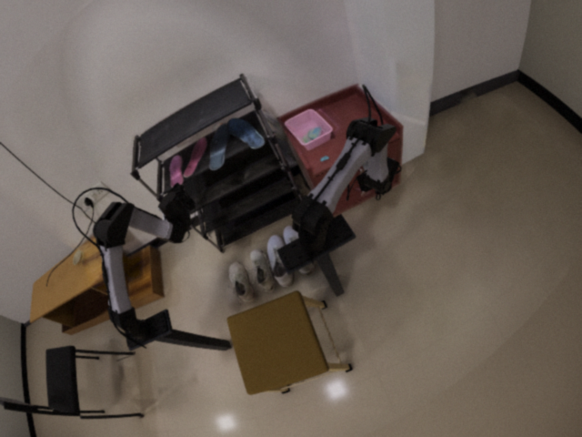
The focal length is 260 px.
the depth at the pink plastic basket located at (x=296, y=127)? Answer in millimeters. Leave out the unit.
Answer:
1198
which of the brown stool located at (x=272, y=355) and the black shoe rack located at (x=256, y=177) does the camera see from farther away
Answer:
black shoe rack
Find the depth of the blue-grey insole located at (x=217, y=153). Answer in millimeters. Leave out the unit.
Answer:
1035
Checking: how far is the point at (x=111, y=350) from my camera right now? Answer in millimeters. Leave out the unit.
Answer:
1333
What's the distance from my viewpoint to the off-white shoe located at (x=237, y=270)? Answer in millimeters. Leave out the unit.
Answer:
1310
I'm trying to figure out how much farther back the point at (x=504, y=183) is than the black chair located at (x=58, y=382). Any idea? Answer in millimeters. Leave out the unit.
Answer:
375
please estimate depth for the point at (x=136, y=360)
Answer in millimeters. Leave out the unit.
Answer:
1259
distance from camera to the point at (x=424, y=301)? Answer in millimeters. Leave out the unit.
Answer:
1044
